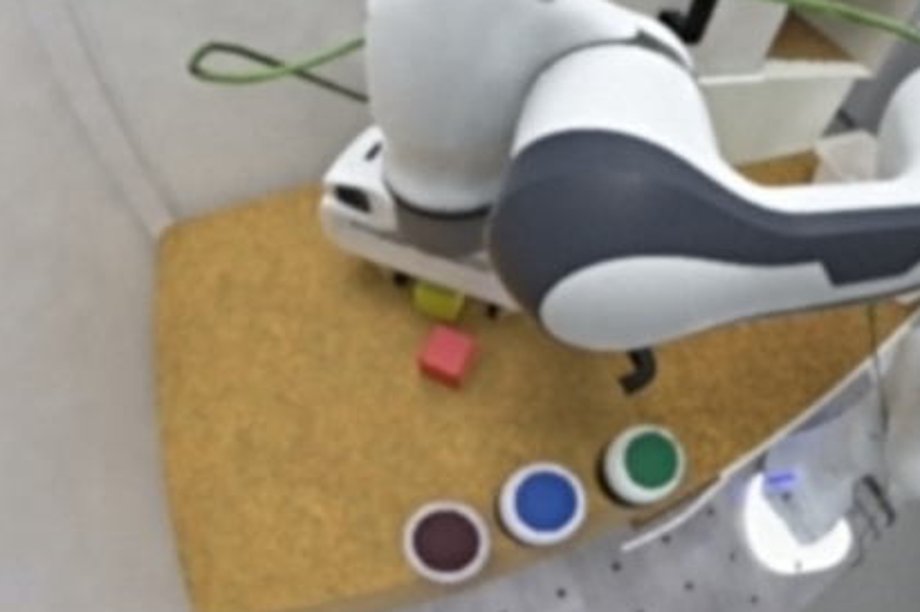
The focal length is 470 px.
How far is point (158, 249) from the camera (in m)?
0.424
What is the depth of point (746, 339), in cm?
65.2
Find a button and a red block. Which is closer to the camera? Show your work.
Button: pixel (555, 505), depth ~ 28.3 cm
Red block: pixel (454, 355), depth ~ 35.7 cm
Comparison: 28.3 < 35.7
Closer to the camera: button
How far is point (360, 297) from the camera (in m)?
0.420
